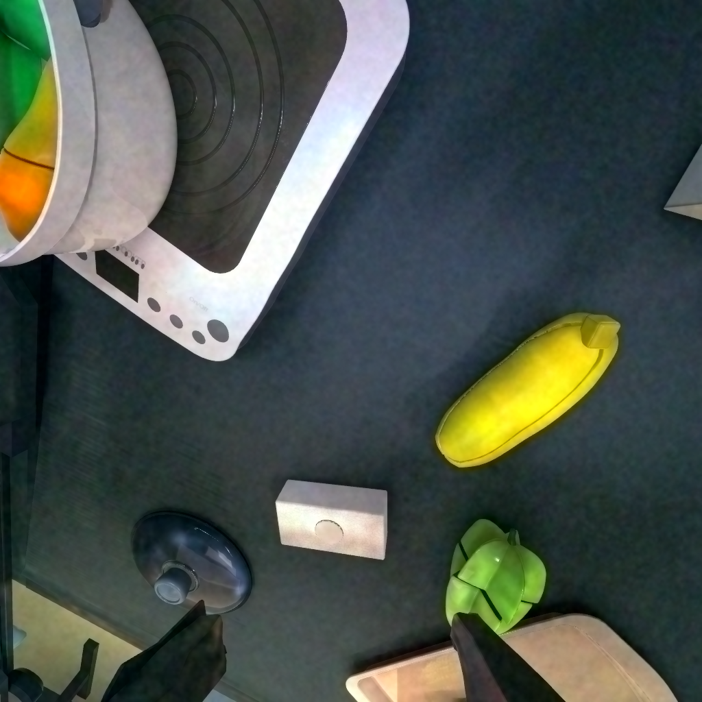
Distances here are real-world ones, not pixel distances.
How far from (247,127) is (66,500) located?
1.145ft

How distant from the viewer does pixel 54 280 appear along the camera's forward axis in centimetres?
21.4

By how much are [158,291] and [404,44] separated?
0.493 feet

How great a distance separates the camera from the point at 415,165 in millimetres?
153

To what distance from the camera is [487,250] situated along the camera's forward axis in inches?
6.25

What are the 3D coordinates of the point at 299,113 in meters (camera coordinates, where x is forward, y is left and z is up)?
(0.126, 0.020, 0.093)

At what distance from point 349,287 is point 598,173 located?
0.12 m

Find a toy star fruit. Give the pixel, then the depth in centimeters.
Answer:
(487, 552), 18.0 centimeters

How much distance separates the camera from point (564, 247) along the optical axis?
152 mm

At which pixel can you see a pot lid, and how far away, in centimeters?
(211, 567), 25.9 centimeters

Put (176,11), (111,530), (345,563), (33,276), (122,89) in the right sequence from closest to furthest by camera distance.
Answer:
(122,89) → (176,11) → (33,276) → (345,563) → (111,530)

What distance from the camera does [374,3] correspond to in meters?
0.11

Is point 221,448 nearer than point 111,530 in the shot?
Yes

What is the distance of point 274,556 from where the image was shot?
0.848 feet

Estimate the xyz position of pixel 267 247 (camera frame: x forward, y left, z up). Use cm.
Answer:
(14.5, 3.8, 4.7)

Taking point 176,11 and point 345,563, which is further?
point 345,563

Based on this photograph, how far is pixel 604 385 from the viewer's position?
168mm

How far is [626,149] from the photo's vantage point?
0.14 meters

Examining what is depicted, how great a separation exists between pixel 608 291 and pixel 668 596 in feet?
0.66
